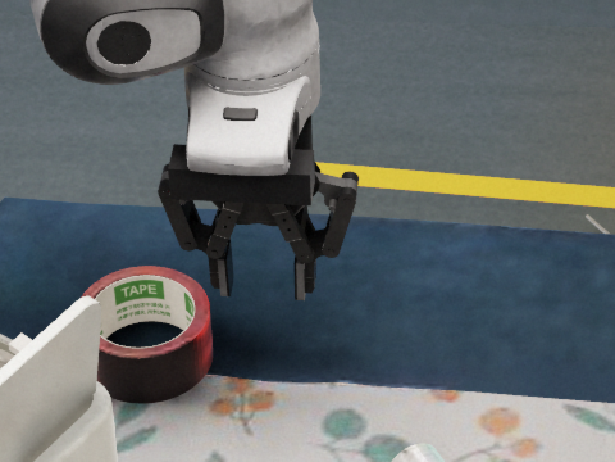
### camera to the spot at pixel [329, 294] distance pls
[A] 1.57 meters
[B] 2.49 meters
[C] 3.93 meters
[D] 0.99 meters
[A] 1.57 meters

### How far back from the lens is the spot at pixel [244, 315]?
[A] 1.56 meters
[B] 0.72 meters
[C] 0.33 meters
[A] 1.56 meters

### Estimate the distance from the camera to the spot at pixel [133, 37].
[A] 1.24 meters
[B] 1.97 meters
[A] 1.24 meters

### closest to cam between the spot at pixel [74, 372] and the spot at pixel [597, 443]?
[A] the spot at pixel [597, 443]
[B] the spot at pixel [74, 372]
[B] the spot at pixel [74, 372]

